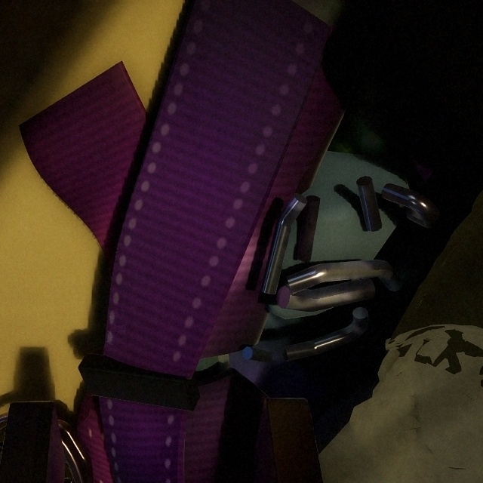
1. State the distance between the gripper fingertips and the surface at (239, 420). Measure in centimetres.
Distance from the claw tips to the surface at (239, 420) is estimated at 2.3 cm.
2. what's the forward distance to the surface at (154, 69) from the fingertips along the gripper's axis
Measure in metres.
The axial distance from the jaws to the surface at (154, 69) is 0.061 m.
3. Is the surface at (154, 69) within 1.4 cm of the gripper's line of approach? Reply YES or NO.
NO.
